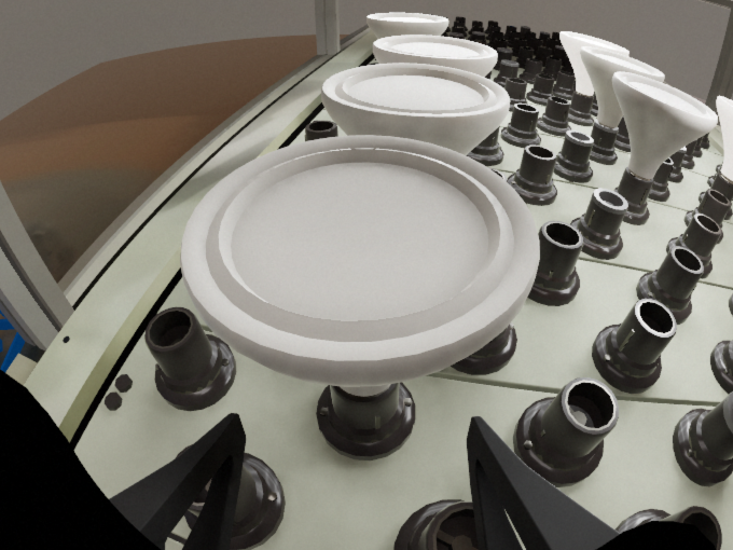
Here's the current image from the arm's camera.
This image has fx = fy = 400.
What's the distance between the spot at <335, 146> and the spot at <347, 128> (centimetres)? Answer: around 5.6 cm
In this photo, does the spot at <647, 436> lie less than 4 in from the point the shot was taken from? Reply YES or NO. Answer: NO
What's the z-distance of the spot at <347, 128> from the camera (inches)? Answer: around 8.6 in
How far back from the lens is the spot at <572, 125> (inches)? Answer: around 22.9 in
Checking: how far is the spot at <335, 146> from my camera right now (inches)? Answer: around 6.7 in
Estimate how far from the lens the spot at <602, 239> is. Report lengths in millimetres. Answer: around 331 mm
